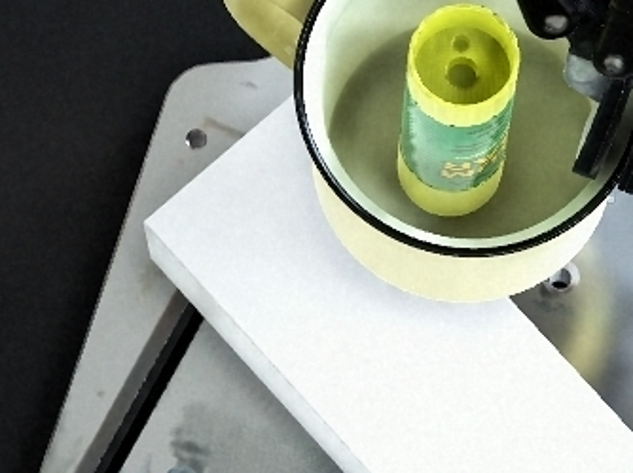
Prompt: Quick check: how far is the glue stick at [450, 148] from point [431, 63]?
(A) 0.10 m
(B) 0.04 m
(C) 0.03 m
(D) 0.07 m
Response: C

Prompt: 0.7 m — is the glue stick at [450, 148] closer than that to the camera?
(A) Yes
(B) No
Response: B

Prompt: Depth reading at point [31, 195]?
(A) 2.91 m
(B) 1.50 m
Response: B

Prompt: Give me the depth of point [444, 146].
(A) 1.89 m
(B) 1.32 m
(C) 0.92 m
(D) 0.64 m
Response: B

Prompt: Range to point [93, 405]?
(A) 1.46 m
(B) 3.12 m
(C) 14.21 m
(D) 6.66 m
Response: A

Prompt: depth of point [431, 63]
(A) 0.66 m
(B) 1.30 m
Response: B

